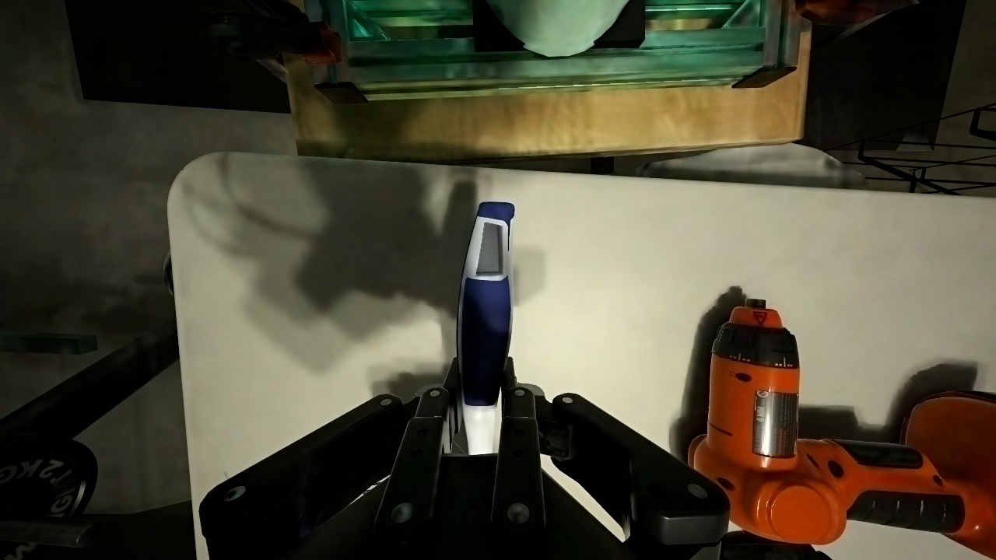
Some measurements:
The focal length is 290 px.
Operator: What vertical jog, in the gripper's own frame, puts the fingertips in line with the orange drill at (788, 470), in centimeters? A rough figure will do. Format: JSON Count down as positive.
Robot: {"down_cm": 8}
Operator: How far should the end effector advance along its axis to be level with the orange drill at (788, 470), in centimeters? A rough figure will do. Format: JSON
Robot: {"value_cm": 2}
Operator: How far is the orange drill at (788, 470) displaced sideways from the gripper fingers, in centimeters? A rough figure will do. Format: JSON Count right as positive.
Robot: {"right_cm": 20}
